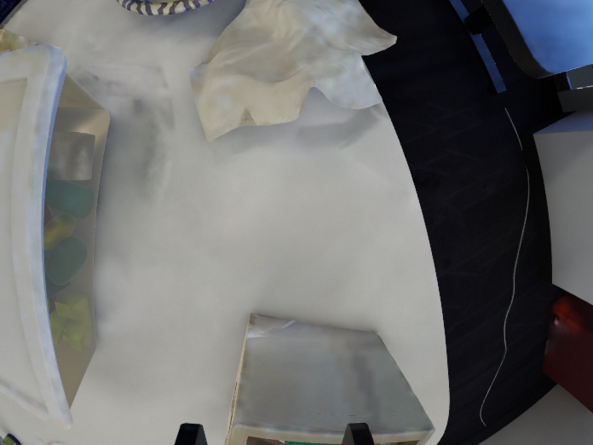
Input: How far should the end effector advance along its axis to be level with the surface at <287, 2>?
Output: 156mm.
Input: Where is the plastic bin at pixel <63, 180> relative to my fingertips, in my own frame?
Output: 162mm left, then 86mm up, then 119mm forward.
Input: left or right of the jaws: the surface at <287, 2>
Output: Right.
